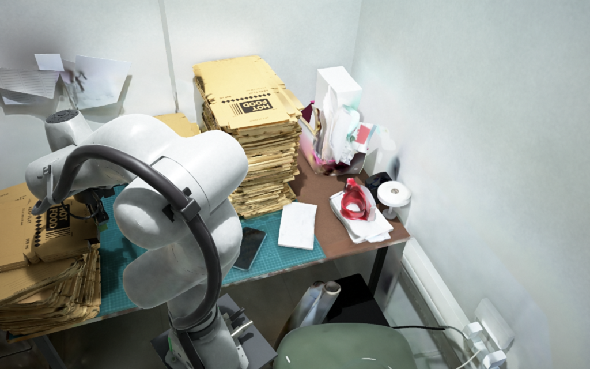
Operator: What's the range from the camera to the surface at column 103, row 236? (in cm) Digits only.
Robot: 145.1
Operator: Now determine: the surface at column 62, row 133 or the surface at column 356, row 209, which is farther from the camera?
Robot: surface at column 356, row 209
Operator: Let me know whether the surface at column 162, row 242 is farther from the camera than 30 cm. True or false?
Robot: True.
Operator: Would you say the surface at column 115, row 249 sits under 300 cm away from the camera? True or false?
Robot: True.
Operator: Do you think the surface at column 233, row 347 or the surface at column 60, row 133 is closer to the camera?
Robot: surface at column 60, row 133
